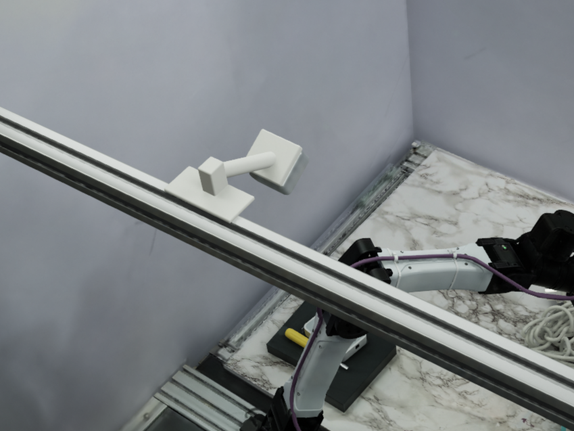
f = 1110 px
(1) Range to the coiled white cable at (x=558, y=318)? No need to be exact.
Solution: roughly 202 centimetres
(2) what is distance between the spot at pixel (x=520, y=226) and the coiled white cable at (x=558, y=318)
No need to be exact.
Solution: roughly 26 centimetres
(3) How much larger is the depth of the spot at pixel (x=547, y=200) than that of the spot at pixel (x=311, y=417)? No need to be exact.
Solution: roughly 46 centimetres
(4) Give me the depth of the spot at pixel (x=449, y=227). No need to be exact.
Solution: roughly 224 centimetres
(5) Depth reading at the spot at pixel (x=520, y=226)? No need to be exact.
Solution: roughly 222 centimetres
(6) Estimate how far from the lens the spot at pixel (x=564, y=201) is. No need to be exact.
Solution: roughly 226 centimetres
